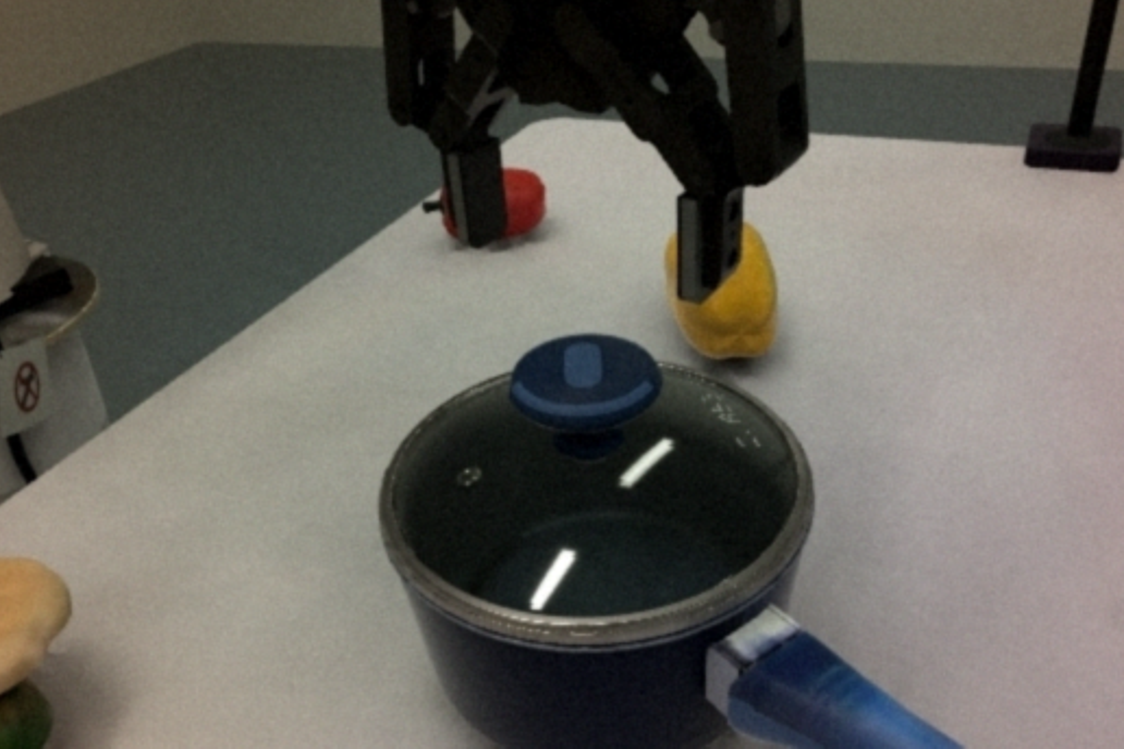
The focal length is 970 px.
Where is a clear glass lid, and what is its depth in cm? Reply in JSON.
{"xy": [567, 549], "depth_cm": 33.8}
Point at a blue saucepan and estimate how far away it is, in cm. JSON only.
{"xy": [746, 652], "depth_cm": 32.7}
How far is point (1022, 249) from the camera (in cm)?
71.0
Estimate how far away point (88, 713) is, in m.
0.426
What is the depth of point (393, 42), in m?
0.333
